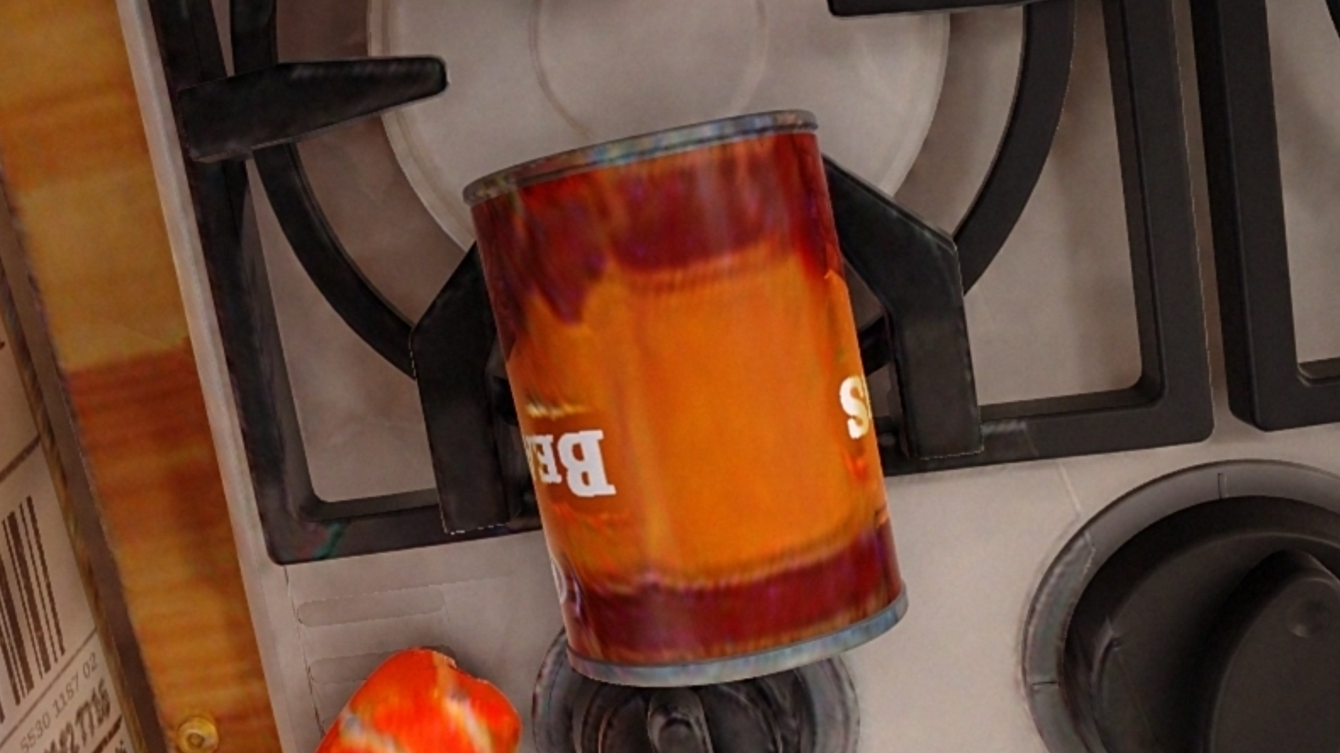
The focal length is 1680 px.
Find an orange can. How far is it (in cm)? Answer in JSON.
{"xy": [742, 440], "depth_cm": 19.5}
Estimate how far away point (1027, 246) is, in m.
0.241
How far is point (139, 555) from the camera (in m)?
0.289
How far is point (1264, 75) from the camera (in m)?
0.221
